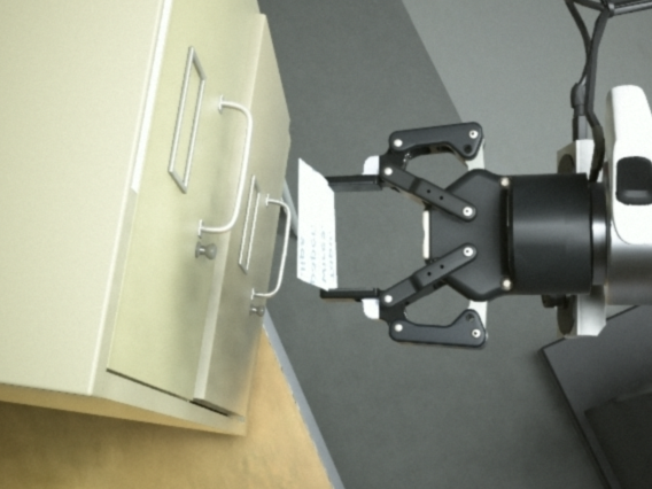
sensor-to-paper label @ column 323, row 249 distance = 2 ft.
pixel column 302, row 2 distance from viewpoint = 8 ft.
pixel column 444, row 22 z distance from camera = 8 ft.
3D distance between pixel column 272, row 248 and the paper label @ column 323, row 249 = 2 ft.
depth diff pixel column 517, row 9 - pixel column 36, row 47 = 6 ft.
front-most of pixel column 644, row 443, pixel column 253, row 455 = Pixel column 253, row 455.
pixel column 272, row 248 camera depth = 4 ft.
